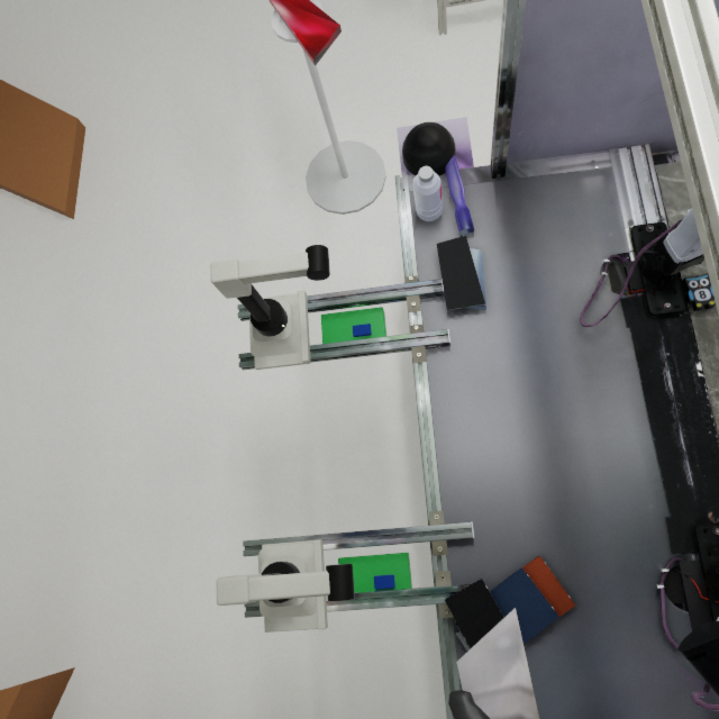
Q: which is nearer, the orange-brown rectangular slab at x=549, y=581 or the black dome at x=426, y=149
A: orange-brown rectangular slab
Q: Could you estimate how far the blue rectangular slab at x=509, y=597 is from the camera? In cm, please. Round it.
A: 119
